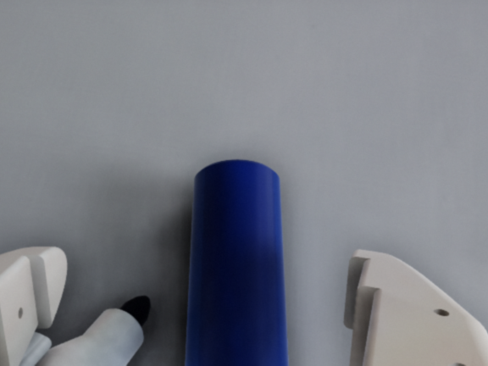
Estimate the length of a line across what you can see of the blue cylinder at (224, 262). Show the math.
True span ≈ 1.6 cm
Opposite edges: (189, 262), (283, 262)
Span in pixels = 283 − 189 = 94 px
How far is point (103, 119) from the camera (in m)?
0.112
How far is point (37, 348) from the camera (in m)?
0.069
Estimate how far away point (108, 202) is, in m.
0.103
